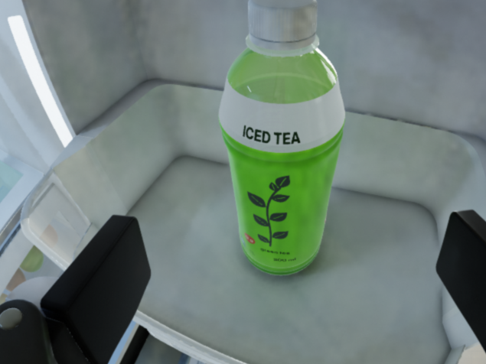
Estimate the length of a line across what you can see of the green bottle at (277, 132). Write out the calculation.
Real span ≈ 6.0 cm
Edges: (224, 142), (345, 121)
Span in the image = √((345 - 224)² + (142 - 121)²) = 123 px
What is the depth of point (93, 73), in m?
0.22
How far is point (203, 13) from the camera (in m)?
0.22
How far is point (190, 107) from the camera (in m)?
0.29
